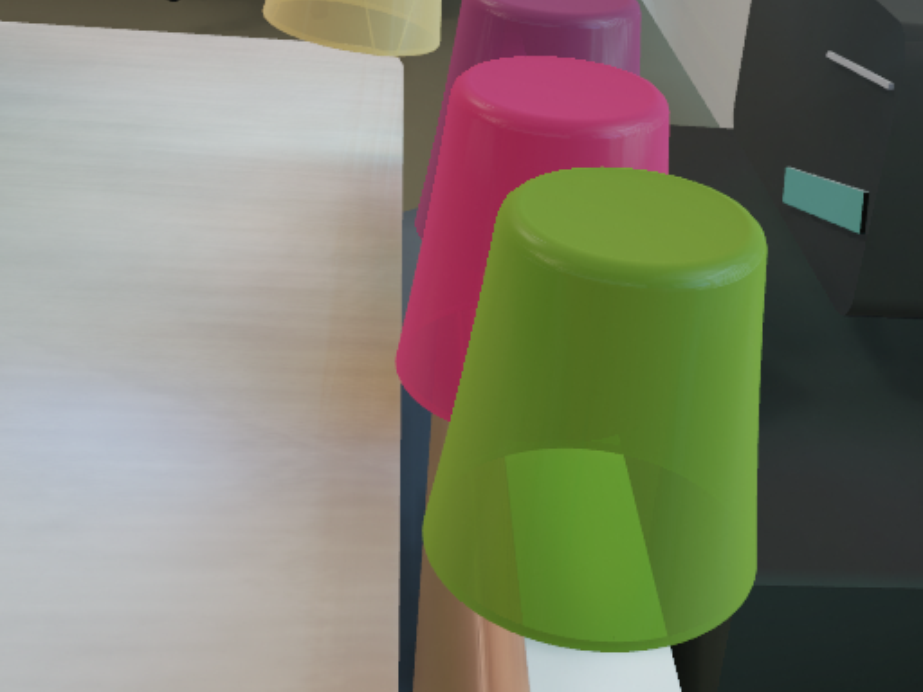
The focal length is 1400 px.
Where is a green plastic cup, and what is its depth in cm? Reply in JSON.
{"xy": [613, 292], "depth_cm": 26.6}
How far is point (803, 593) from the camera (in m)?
1.219
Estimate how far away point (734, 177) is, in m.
2.062
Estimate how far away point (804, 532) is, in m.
1.286
